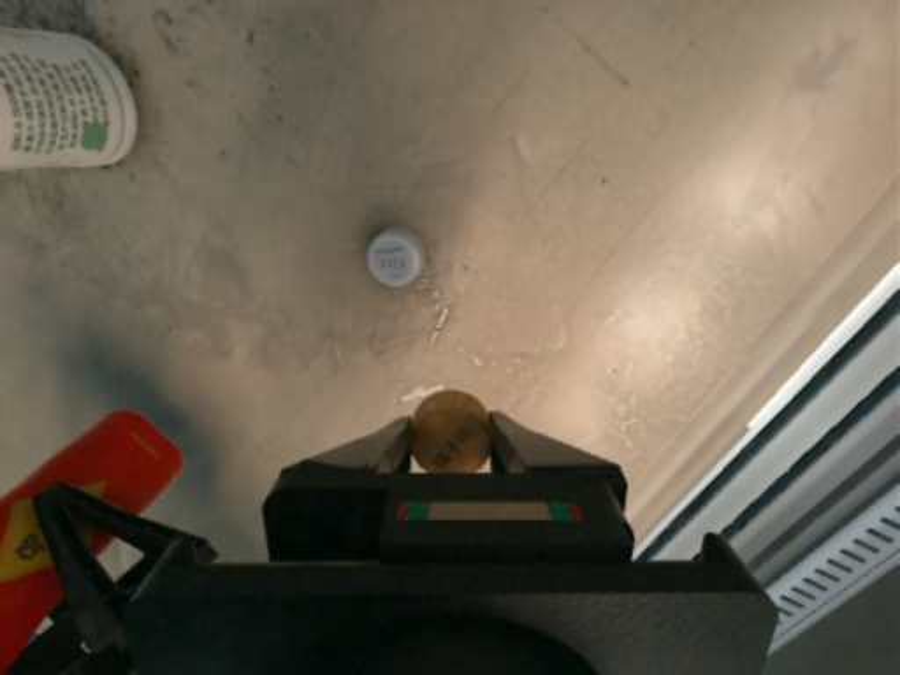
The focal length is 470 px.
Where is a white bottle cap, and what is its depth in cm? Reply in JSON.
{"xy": [408, 259], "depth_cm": 25.7}
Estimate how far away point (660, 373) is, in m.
0.27
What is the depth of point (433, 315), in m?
0.28
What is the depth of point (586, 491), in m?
0.09
